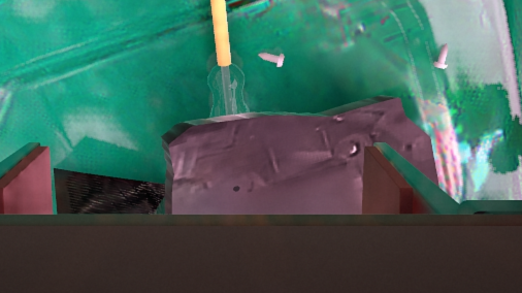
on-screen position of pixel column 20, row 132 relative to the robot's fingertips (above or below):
above
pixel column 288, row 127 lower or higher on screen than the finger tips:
higher
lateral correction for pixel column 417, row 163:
right
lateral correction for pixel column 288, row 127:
right
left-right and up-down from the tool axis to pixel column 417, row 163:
right 0.10 m, then down 0.03 m
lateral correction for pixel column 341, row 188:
right
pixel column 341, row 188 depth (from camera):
0.33 m
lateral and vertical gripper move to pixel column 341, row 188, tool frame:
right 0.06 m, then down 0.04 m
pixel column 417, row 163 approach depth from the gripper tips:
0.13 m
